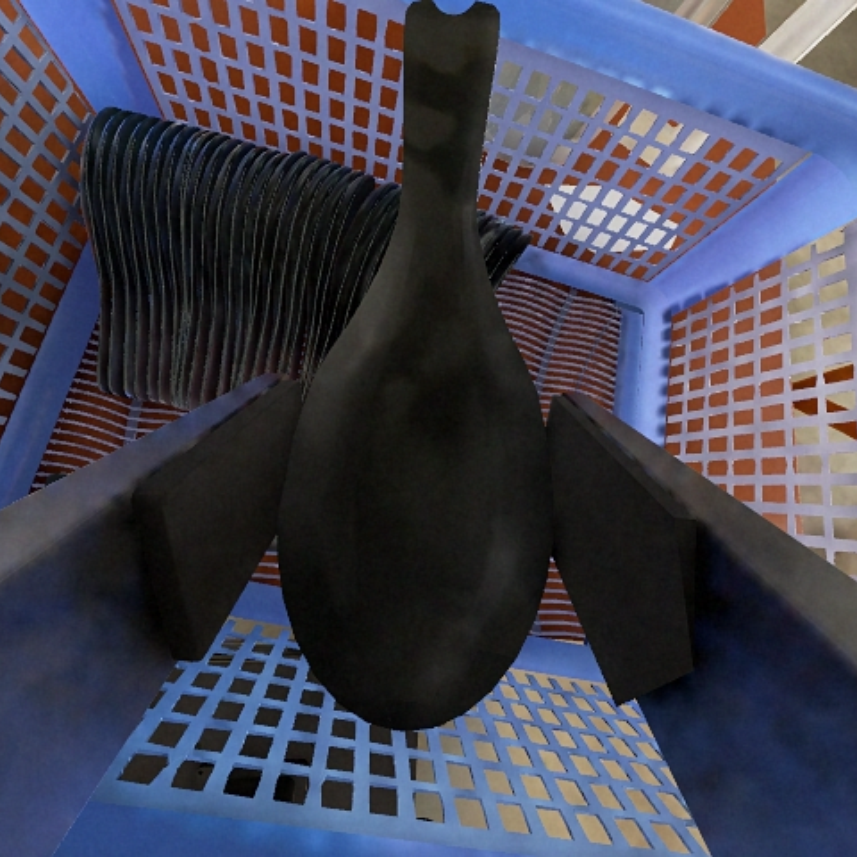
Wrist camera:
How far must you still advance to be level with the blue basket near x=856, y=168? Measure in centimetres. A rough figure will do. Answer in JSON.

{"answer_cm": 16}

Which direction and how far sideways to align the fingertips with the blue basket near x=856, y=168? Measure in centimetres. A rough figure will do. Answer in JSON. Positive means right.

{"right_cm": 21}

